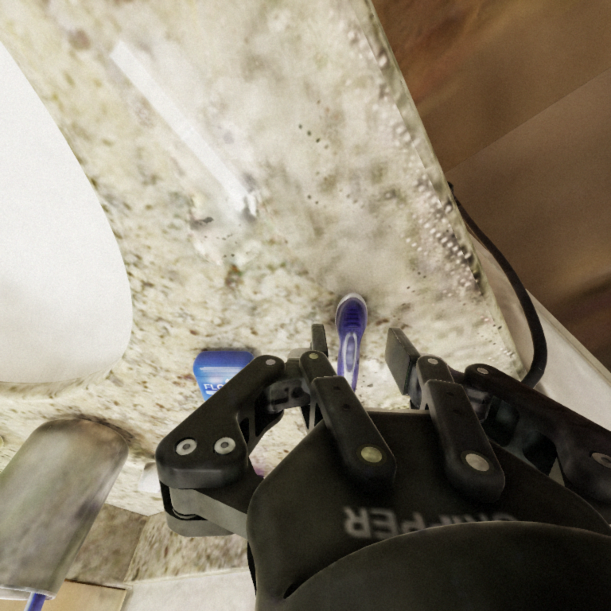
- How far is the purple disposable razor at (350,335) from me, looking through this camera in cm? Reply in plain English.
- I'd say 16.9 cm.
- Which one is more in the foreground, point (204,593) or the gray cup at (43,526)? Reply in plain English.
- The gray cup at (43,526) is nearer the lens.
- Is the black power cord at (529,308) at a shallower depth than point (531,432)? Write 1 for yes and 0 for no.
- 0
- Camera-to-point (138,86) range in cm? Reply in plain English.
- I'd estimate 10.7 cm.
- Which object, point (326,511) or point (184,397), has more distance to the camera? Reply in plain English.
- Point (184,397) lies farther out.
